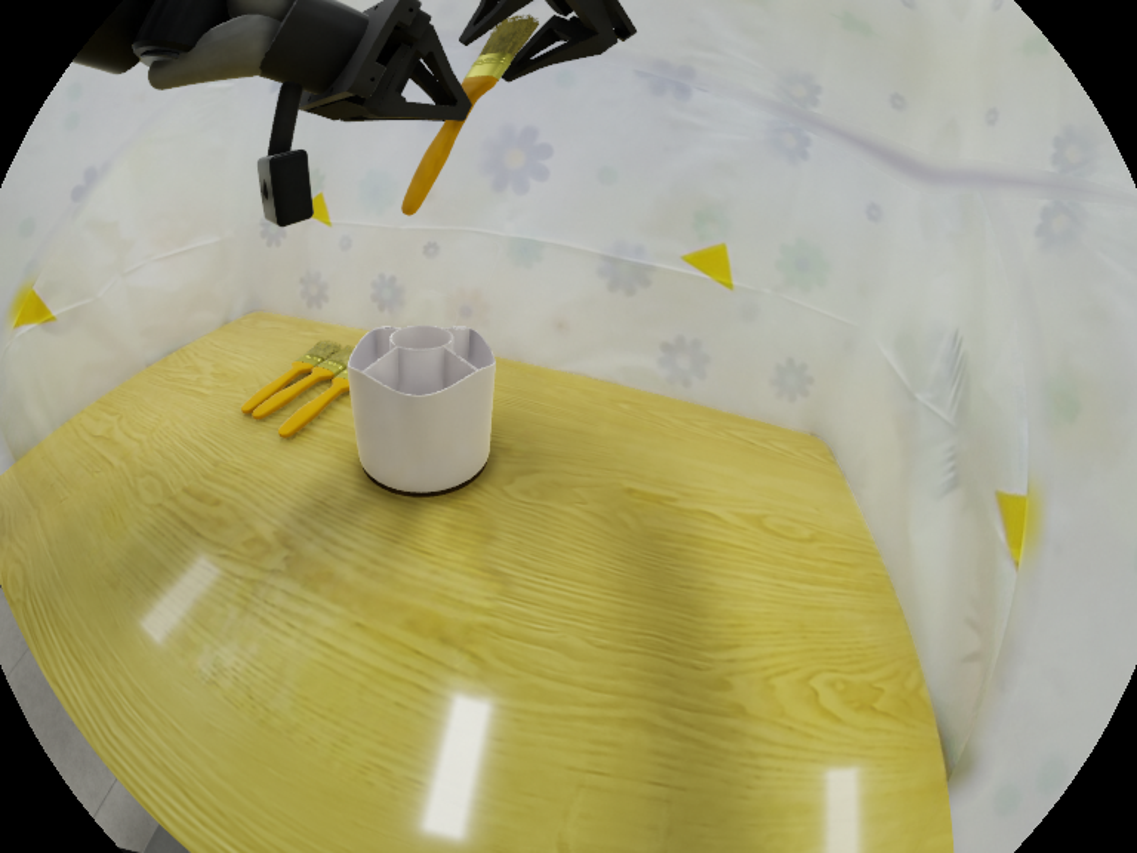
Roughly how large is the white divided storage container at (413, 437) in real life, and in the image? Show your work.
Actual span: about 14.4 cm
Edge pixels: (421, 325), (421, 497)
Apparent span = 497 - 325 = 172 px
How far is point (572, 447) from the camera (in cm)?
42.5
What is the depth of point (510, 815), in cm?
14.9
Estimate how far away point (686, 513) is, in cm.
36.8
